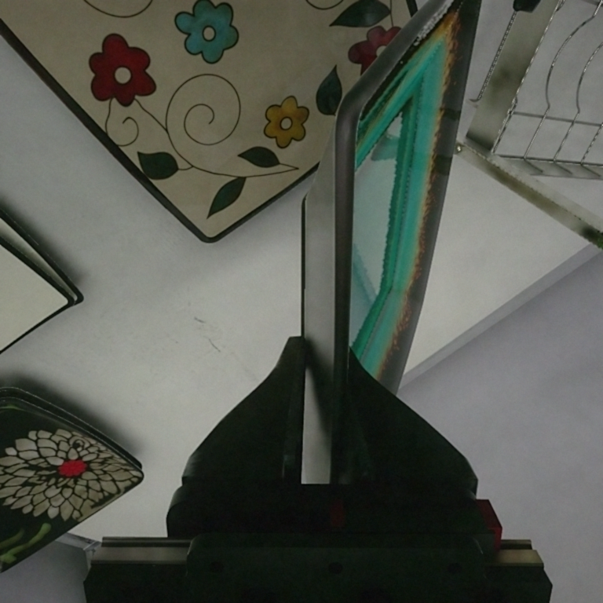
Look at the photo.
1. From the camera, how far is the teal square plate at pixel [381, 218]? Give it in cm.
Roughly 21.5 cm.
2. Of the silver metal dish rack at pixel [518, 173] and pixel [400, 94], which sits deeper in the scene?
Looks like the silver metal dish rack at pixel [518, 173].
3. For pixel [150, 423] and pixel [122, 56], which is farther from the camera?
pixel [150, 423]
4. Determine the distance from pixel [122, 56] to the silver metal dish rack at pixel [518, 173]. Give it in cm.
Around 26.2 cm.
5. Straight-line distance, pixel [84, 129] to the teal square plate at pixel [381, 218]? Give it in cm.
Roughly 22.6 cm in a straight line.
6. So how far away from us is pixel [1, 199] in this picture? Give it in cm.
It's roughly 34.3 cm from the lens.
